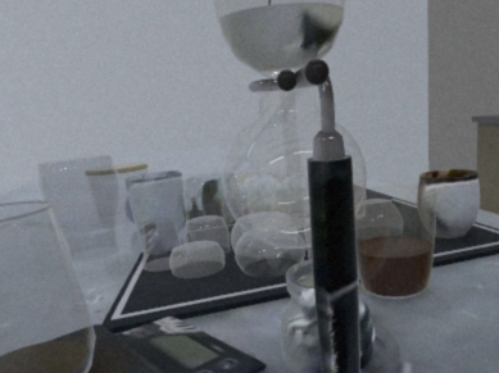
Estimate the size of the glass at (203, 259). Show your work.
True size ≈ 5.8 cm
Edges: (169, 259), (224, 259)
Size in pixels = 224 - 169 = 55 px
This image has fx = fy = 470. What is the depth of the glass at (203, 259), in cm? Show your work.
Distance = focal length · true size / size in pixels = 470 · 5.8 / 55 = 49.6 cm
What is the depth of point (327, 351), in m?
0.263
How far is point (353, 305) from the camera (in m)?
0.254
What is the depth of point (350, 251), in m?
0.244
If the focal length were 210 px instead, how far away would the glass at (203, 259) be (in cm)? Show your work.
Distance = focal length · true size / size in pixels = 210 · 5.8 / 55 = 22.1 cm
